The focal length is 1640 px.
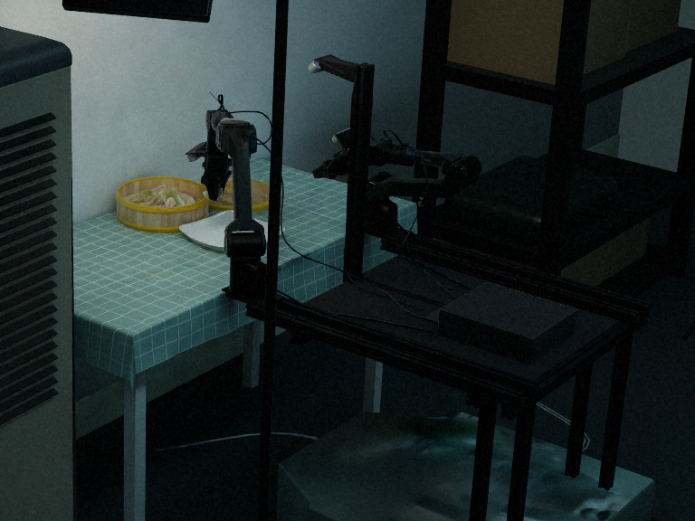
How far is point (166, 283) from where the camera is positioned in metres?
4.160

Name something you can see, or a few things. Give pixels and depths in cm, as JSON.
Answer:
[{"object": "bamboo steamer basket", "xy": [139, 216], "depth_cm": 448.2}]

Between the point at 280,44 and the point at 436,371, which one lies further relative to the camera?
the point at 436,371

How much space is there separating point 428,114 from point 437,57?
0.662ft

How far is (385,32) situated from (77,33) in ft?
4.976

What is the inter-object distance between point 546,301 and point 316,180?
113.6 centimetres

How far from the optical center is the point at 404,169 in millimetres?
5922

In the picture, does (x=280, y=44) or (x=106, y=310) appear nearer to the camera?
(x=280, y=44)

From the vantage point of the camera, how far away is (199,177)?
16.152 feet

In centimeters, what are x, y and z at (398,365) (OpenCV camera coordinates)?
(11.9, 24.6, 381.9)

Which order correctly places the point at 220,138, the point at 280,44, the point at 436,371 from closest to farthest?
the point at 280,44 → the point at 436,371 → the point at 220,138

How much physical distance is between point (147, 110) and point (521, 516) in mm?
1621

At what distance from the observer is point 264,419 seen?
3485 mm

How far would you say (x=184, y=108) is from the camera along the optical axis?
4.777 meters

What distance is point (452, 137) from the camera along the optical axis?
20.177 ft

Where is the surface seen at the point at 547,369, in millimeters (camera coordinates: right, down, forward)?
(469, 256, 3846)

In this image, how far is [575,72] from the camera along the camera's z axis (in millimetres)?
5137

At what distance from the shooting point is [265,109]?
16.778ft
